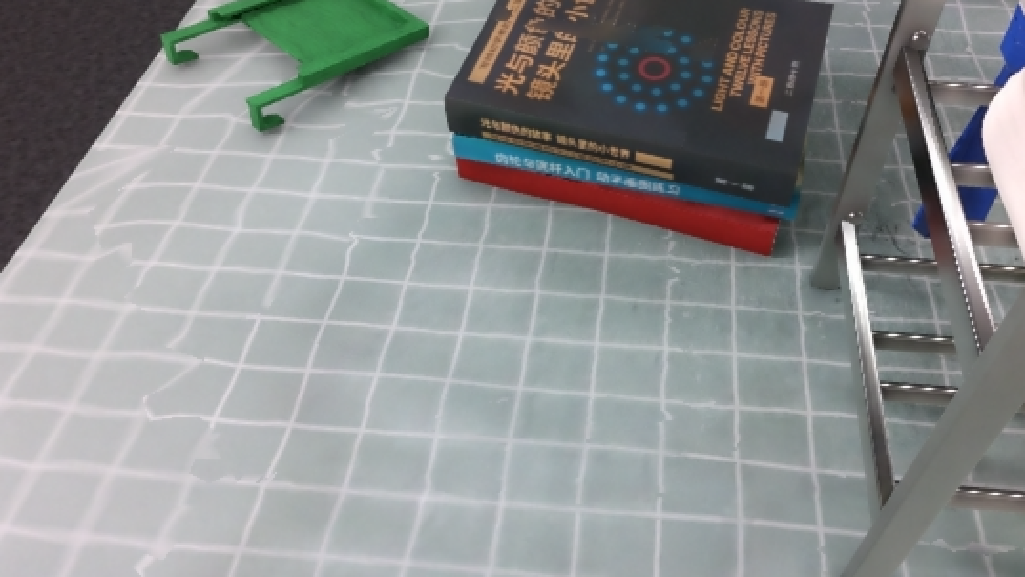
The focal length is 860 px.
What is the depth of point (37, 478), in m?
0.52
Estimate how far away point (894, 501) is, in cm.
39.8
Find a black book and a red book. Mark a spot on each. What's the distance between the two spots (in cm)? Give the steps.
Black book: at (611, 100), depth: about 62.5 cm
Red book: at (586, 193), depth: about 66.1 cm
Gap in the image plane: about 7.1 cm
Depth gap = 66.1 - 62.5 = 3.6 cm
Straight-line distance = sqrt(gap in the image plane^2 + depth gap^2) = sqrt(7.1^2 + 3.6^2) = 8.0 cm
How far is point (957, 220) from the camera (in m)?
0.38
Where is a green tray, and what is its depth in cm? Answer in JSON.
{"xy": [321, 12], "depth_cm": 83.3}
